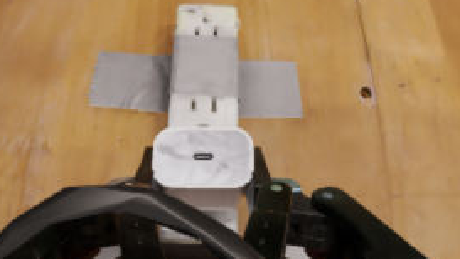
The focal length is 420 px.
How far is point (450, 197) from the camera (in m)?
0.26
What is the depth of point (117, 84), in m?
0.29
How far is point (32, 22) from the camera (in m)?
0.32
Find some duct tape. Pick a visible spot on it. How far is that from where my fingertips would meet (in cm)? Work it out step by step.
Where the fingertips would meet: at (203, 166), depth ~ 20.0 cm
Duct tape: at (164, 74), depth ~ 29.6 cm
Forward = object depth - fingertip depth = 29.6 - 20.0 = 9.6 cm
Right of the fingertips ~ -2.9 cm
Down from the fingertips ~ -5.5 cm
Total distance = sqrt(forward**2 + right**2 + down**2) = sqrt(9.6**2 + (-2.9)**2 + (-5.5)**2) = 11.4 cm
